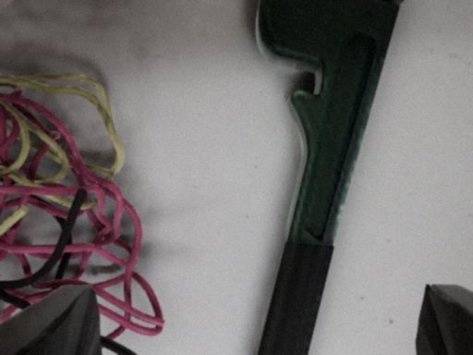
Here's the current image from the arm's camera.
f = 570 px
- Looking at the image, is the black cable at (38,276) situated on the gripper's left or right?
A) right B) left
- B
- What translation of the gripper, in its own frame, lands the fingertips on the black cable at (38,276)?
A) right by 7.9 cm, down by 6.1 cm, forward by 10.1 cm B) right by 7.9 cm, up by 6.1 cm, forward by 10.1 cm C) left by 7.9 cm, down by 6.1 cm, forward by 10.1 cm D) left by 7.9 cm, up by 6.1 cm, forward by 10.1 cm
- C
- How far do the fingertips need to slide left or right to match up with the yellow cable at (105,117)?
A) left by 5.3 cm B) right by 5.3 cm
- A
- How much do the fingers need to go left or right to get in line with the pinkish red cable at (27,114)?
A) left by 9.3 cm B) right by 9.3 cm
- A
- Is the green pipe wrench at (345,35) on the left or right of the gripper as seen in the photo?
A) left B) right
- B
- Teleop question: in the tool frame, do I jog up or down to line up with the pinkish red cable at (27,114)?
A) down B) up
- A
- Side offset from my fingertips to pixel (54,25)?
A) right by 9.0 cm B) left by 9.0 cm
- B
